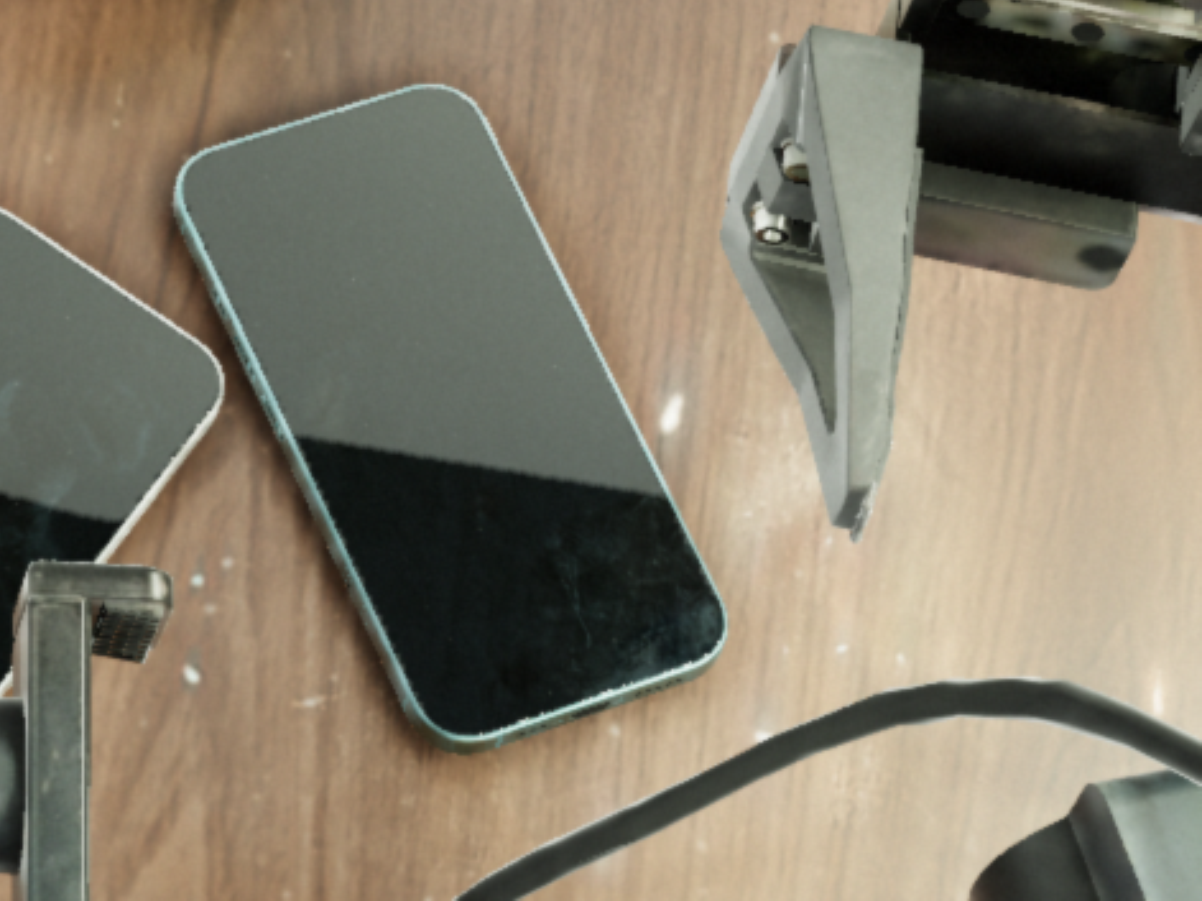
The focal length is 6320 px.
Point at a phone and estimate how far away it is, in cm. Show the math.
Position in the image: (427, 481)
Edge pixels: (298, 485), (596, 346)
Size in the image = √((596 - 298)² + (485 - 346)²) = 329 px
Actual size ≈ 7.2 cm
Distance from the camera = focal length · actual size / size in the image = 6320 · 7.2 / 329 = 138.3 cm
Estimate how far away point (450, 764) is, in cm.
128.6
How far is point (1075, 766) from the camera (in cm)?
131.3
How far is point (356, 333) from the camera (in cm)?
132.1
